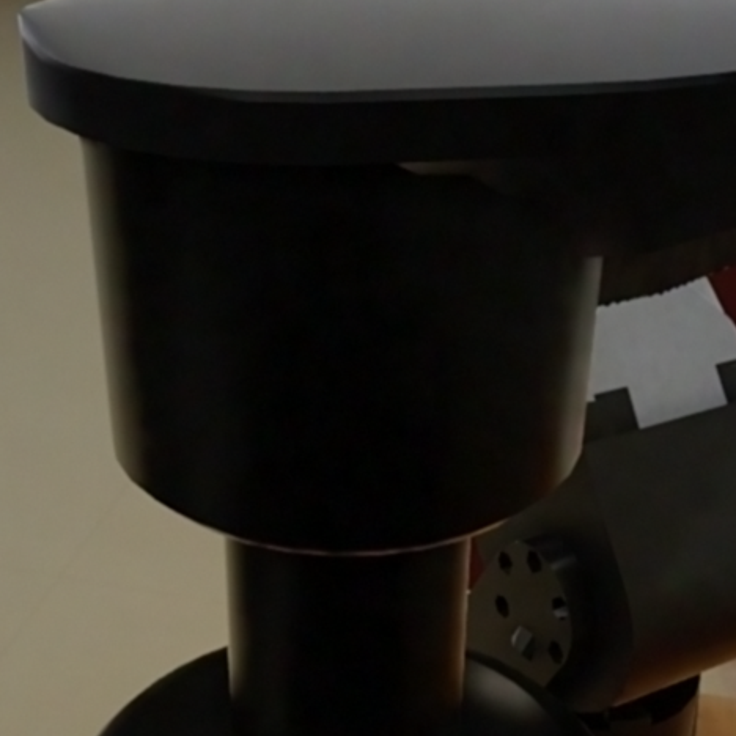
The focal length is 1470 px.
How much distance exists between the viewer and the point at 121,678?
1622 millimetres

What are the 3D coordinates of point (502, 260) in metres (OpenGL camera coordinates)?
(0.004, 0.003, -0.042)

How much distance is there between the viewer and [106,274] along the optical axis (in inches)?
1.78

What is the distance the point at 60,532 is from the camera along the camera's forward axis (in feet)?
6.186

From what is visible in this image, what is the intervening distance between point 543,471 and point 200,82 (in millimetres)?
17

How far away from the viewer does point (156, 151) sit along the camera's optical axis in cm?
3.9

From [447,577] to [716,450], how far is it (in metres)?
0.330

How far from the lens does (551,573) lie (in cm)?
36.1

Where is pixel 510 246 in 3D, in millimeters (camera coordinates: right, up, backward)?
(4, 3, -42)

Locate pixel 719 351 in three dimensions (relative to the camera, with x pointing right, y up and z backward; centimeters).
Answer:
(9.1, 0.4, -38.2)

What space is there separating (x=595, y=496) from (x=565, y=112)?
32.0cm

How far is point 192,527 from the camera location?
1902 millimetres

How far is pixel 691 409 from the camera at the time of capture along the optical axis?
0.374 m

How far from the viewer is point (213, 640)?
168.8 cm

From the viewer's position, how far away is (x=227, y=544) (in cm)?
5.2
